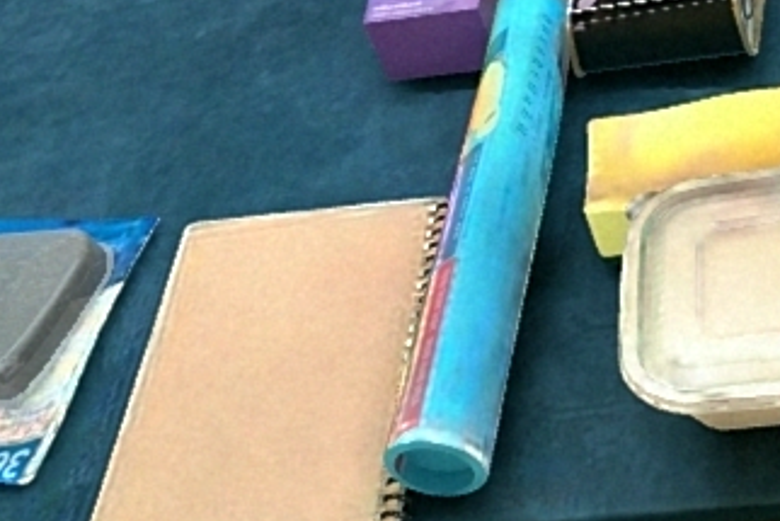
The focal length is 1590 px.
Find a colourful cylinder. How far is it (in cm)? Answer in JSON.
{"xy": [439, 425], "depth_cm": 67.6}
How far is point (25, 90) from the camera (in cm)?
100.9
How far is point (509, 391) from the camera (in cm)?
73.5
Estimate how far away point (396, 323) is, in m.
0.768
